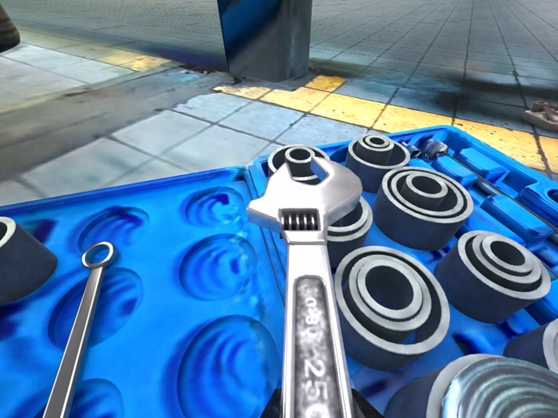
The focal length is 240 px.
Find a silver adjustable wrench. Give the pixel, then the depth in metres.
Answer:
[312, 406], 0.074 metres

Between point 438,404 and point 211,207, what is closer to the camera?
point 438,404

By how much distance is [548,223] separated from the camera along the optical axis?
0.808ft

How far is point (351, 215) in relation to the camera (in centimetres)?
25.7

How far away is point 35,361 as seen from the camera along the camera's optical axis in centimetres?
18.9

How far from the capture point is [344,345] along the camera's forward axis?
18.5 cm

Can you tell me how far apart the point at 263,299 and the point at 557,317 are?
0.23 meters

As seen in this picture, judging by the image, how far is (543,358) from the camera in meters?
0.15

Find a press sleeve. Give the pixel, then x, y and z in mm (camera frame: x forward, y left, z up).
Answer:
[427, 234], at (230, -148, -25)

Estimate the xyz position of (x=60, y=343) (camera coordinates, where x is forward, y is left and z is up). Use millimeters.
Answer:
(204, 178, -110)

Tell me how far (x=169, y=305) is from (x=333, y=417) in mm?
183

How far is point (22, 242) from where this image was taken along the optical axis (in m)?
0.21

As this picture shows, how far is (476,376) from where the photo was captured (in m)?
0.11

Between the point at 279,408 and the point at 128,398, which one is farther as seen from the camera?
the point at 128,398

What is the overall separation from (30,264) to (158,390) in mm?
162

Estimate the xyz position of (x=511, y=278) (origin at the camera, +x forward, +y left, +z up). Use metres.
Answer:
(0.172, -0.174, -0.052)

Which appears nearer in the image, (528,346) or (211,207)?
(528,346)

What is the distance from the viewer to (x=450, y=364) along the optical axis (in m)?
0.12
